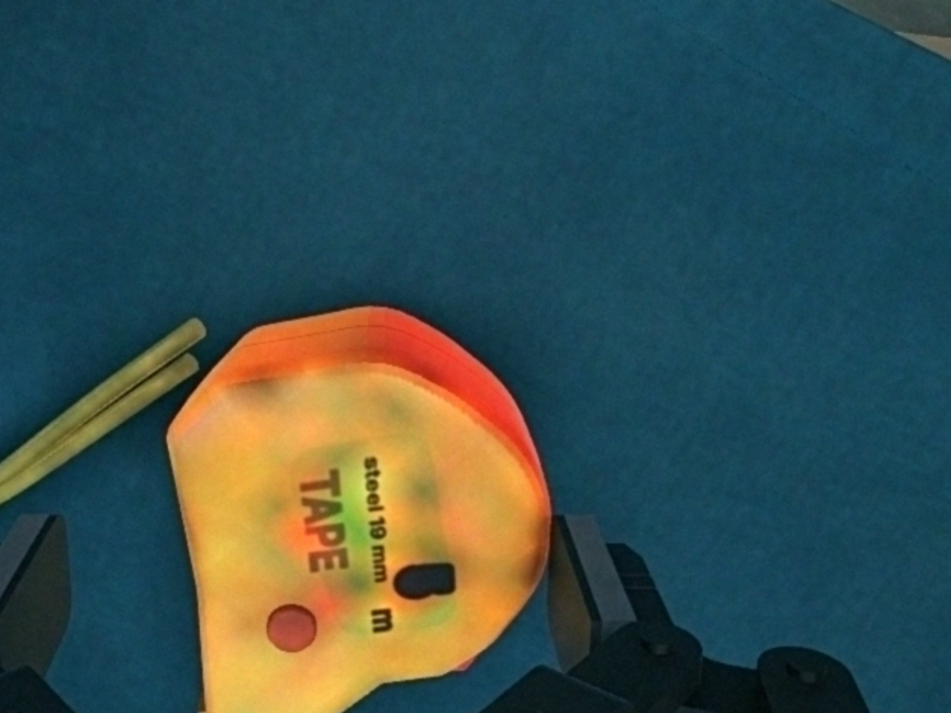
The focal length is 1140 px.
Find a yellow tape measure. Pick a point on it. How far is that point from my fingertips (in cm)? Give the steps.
Where the fingertips would meet: pixel (310, 546), depth ≈ 20.8 cm
Yellow tape measure: pixel (329, 495), depth ≈ 19.7 cm
Ahead = object depth - fingertip depth = 19.7 - 20.8 = -1.1 cm
Right of the fingertips ≈ 0.4 cm
Down from the fingertips ≈ -1.1 cm
Straight-line distance = √(ahead² + right² + down²) = √((-1.1)² + 0.4² + (-1.1)²) = 1.6 cm
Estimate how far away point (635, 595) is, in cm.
17.8
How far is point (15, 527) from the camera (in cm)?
19.2
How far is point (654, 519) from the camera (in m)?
0.238
